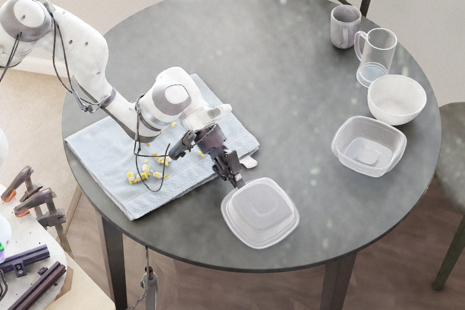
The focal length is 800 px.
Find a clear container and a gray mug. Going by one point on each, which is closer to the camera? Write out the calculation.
Clear container: at (257, 228), depth ~ 194.7 cm
Gray mug: at (352, 16), depth ~ 243.5 cm
Comparison: 194.7 < 243.5
Closer: clear container
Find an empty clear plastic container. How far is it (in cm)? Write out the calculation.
Position in the image: (365, 156)
Edges: (337, 130), (398, 160)
Size in the image = sqrt((398 - 337)**2 + (160 - 130)**2) = 68 px
Actual size ~ 18.3 cm
Distance from the camera = focal length * actual size / size in the image = 800 * 18.3 / 68 = 215.3 cm
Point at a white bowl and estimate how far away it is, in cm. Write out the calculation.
Position in the image: (405, 102)
Edges: (367, 99), (426, 99)
Size in the image = 426 - 367 = 59 px
Actual size ~ 16.4 cm
Distance from the camera = focal length * actual size / size in the image = 800 * 16.4 / 59 = 222.4 cm
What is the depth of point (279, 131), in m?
2.23
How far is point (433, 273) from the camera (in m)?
2.83
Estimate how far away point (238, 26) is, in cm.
248.9
